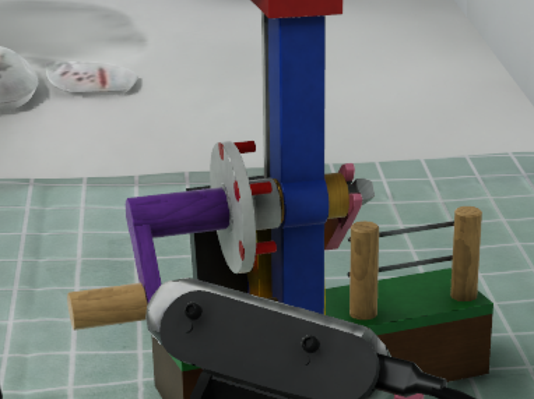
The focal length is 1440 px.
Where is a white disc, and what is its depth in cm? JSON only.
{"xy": [241, 249], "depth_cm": 61.4}
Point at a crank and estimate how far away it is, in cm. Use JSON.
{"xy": [122, 307], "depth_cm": 59.9}
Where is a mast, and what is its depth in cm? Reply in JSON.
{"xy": [302, 71], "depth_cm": 60.7}
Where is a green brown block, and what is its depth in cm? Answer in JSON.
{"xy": [443, 334], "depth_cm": 85.1}
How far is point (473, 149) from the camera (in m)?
1.264
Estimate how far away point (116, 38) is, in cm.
150.7
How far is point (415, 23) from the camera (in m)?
1.629
